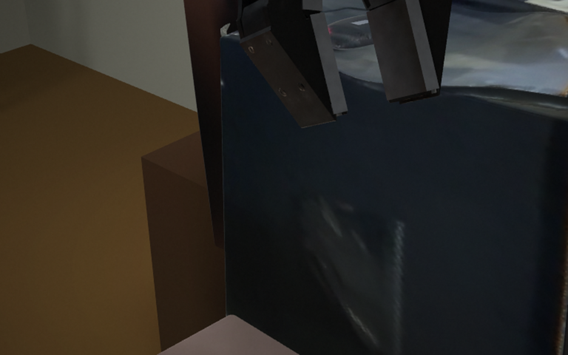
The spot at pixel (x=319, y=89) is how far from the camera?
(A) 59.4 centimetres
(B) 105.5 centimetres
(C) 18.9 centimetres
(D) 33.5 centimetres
D
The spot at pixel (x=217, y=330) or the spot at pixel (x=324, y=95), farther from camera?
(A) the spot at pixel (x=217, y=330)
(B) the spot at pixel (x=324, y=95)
A
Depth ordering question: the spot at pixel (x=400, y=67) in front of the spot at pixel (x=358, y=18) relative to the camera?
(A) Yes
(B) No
A
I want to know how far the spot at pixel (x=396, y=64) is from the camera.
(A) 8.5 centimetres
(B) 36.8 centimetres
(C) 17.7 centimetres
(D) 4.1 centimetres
B
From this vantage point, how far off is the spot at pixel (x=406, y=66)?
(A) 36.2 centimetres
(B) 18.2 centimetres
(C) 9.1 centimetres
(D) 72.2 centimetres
A
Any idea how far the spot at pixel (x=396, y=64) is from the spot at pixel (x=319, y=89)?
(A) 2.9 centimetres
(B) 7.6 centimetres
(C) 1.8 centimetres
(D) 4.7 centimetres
D
